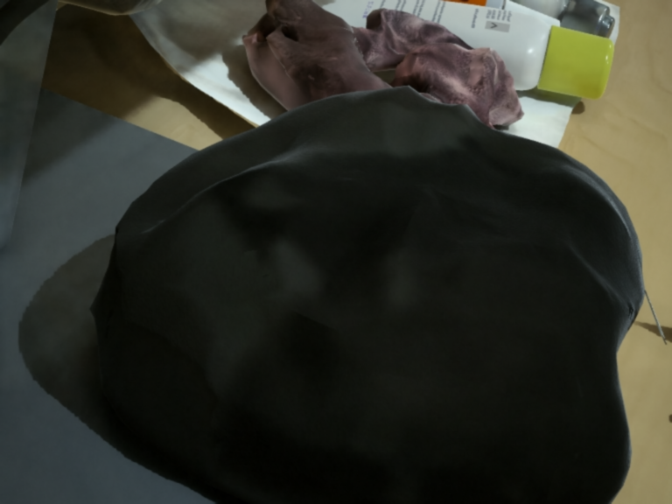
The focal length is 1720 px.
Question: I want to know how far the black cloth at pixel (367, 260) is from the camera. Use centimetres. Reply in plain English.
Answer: Around 38.5 cm.

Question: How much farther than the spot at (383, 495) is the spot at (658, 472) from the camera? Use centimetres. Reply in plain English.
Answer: Just about 8.7 cm.

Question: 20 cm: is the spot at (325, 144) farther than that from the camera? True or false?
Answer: true

